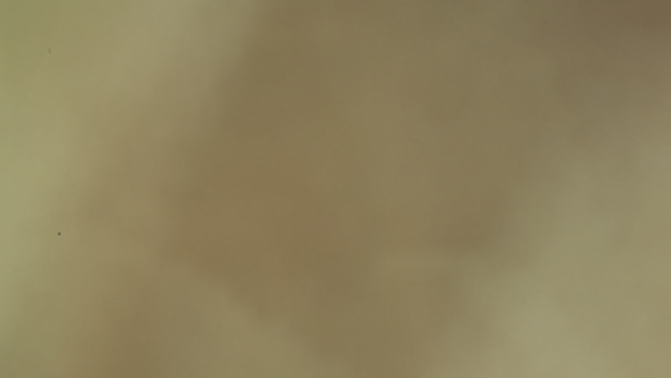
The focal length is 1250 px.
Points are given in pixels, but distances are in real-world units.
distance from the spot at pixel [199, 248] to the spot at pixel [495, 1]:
6 cm
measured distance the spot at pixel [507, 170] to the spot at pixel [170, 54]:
6 cm
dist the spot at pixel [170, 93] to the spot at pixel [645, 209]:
8 cm
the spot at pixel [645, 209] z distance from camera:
21 cm
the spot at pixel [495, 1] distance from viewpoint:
22 cm
